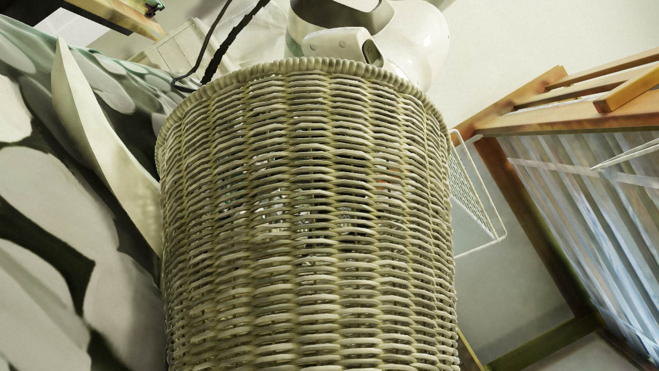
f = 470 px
Behind the cream cloth @ x=148, y=220, at a greater camera distance, sits the wire rack @ x=455, y=153, by 468mm.
Measured from the camera, the farther of the surface at x=134, y=147 and the white clothes hanger @ x=616, y=159 is the white clothes hanger @ x=616, y=159.
The surface at x=13, y=158 sits 291mm from the camera.
The z-distance from the camera to the woven wicker basket @ x=224, y=334 is 281mm.
From the lens, the surface at x=426, y=309 is about 306mm away.
The surface at x=118, y=23 is at a depth of 810mm.
Of the pair the surface at x=413, y=93 and the surface at x=3, y=309, the one farther out is the surface at x=413, y=93.
Measured from the camera, the surface at x=97, y=288 is 285mm away.
